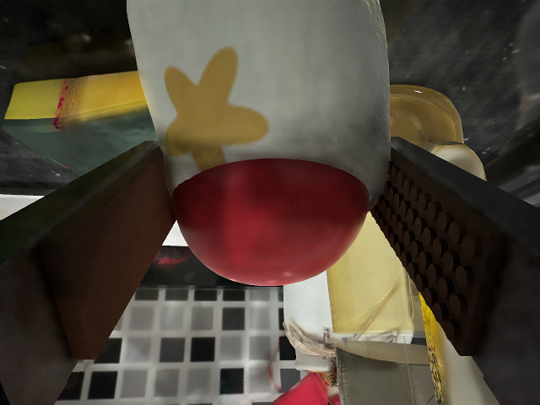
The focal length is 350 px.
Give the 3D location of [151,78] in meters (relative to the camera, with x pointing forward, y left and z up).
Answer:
(0.085, 0.028, 0.030)

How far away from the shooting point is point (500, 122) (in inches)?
8.04

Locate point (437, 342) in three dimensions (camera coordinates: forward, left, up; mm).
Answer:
(116, -55, -46)

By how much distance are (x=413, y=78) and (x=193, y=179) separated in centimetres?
13.7

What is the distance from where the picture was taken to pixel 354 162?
7.3 centimetres

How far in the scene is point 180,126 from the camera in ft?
0.251

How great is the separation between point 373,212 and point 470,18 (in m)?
0.101

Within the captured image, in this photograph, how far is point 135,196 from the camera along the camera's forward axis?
2.69 inches

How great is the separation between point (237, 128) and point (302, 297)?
0.244 meters

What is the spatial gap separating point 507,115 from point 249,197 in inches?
7.55

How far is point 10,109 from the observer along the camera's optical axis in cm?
16.4

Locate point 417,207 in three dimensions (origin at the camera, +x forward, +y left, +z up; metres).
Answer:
(0.067, -0.028, -0.001)

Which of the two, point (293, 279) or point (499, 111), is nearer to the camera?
point (293, 279)

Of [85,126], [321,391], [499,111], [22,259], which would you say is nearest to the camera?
[22,259]

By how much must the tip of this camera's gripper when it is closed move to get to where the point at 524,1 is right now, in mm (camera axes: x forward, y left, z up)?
(31, -94, 67)

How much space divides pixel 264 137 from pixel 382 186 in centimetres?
3.2

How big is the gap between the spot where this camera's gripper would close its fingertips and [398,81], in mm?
107

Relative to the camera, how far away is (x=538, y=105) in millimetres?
189

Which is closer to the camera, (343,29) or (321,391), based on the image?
(343,29)

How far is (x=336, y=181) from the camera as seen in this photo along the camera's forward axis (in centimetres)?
7.4

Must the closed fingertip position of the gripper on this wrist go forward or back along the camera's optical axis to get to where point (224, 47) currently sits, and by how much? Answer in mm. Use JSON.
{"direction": "back", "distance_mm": 29}

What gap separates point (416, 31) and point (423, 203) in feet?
0.371

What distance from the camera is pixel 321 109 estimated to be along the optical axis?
0.069 m

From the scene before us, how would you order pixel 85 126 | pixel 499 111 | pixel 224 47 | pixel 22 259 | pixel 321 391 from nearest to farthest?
pixel 22 259 → pixel 224 47 → pixel 85 126 → pixel 499 111 → pixel 321 391

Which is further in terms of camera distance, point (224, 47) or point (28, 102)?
point (28, 102)

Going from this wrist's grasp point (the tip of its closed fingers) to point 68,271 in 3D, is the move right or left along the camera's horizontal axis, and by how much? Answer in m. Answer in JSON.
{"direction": "left", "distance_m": 0.027}

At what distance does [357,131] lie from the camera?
0.071 meters
